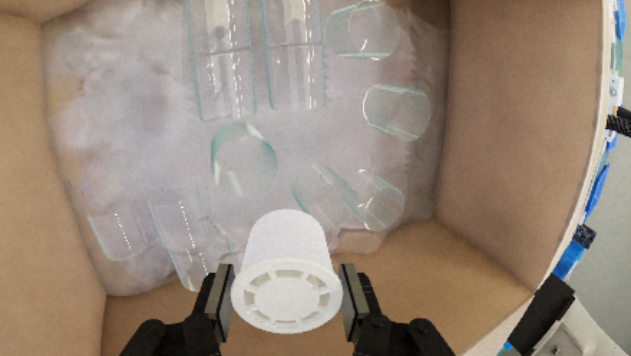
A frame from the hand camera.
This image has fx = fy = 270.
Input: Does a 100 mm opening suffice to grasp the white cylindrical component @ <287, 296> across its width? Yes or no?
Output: yes
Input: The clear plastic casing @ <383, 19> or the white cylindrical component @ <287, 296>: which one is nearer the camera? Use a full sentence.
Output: For the clear plastic casing @ <383, 19> versus the white cylindrical component @ <287, 296>, closer to the camera is the white cylindrical component.
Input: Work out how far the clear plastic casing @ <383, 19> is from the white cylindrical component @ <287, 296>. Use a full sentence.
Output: A straight line from the clear plastic casing @ <383, 19> to the white cylindrical component @ <287, 296> would be 0.250 m long.
